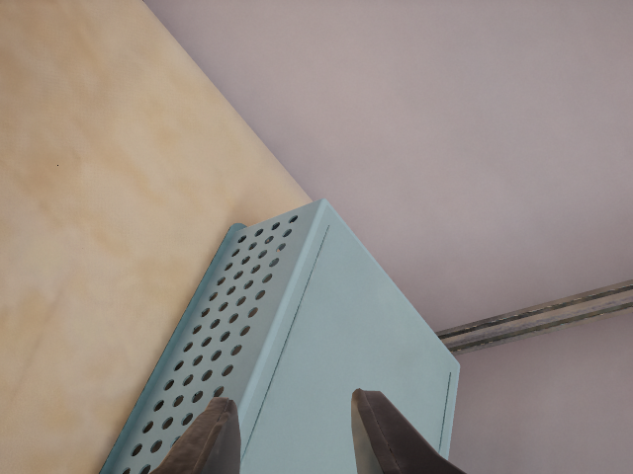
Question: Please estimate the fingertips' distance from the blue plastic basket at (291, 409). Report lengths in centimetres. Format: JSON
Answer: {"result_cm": 25.2}

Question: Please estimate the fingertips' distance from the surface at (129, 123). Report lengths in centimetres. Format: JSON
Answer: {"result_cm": 37.4}

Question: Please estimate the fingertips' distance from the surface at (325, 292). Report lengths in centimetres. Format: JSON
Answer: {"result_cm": 30.5}

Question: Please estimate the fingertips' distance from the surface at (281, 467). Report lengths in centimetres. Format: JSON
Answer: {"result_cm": 24.0}

